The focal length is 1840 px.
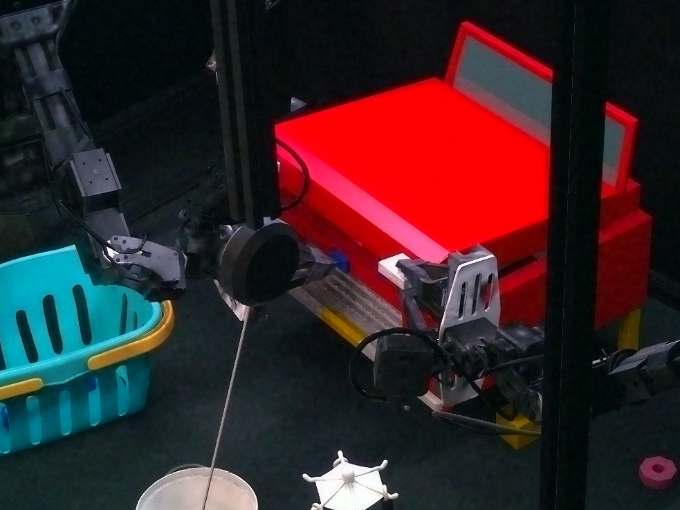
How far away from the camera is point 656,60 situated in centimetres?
192.4

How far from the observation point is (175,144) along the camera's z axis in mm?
2360

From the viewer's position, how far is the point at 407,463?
1.856 m

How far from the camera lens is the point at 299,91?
2428mm

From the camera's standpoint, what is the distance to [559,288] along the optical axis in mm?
986

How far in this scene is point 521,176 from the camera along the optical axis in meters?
1.837

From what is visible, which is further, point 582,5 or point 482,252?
point 482,252

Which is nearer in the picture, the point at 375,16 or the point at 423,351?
the point at 423,351

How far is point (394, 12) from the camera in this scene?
2.202 m

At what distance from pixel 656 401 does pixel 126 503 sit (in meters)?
0.557

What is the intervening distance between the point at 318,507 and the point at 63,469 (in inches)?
16.87

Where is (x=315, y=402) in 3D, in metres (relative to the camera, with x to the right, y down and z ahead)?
(-0.026, 0.156, 1.938)

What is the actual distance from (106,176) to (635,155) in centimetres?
61.3

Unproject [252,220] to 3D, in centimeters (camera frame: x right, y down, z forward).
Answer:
(-4.6, -1.8, 96.6)

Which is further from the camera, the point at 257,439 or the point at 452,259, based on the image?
the point at 257,439

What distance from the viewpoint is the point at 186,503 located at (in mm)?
1796

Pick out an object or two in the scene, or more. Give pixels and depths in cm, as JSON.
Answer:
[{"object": "teal basket", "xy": [82, 362], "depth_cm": 181.8}, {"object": "white utensil holder", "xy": [350, 499], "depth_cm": 153.7}, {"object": "pink ring", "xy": [652, 481], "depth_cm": 180.6}]

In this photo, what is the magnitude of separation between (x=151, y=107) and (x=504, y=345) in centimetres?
96.2
